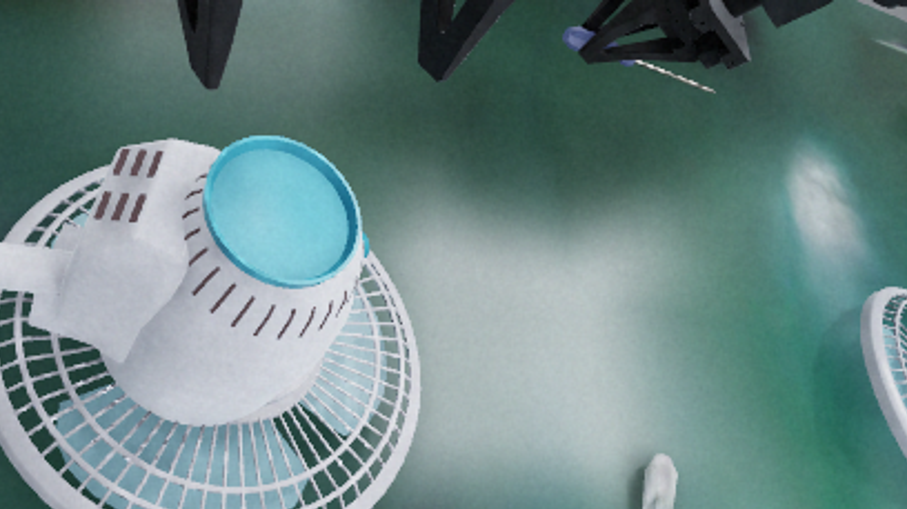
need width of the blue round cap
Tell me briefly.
I'd say 0.058 meters.
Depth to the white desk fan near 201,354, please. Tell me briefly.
That's 0.314 meters.
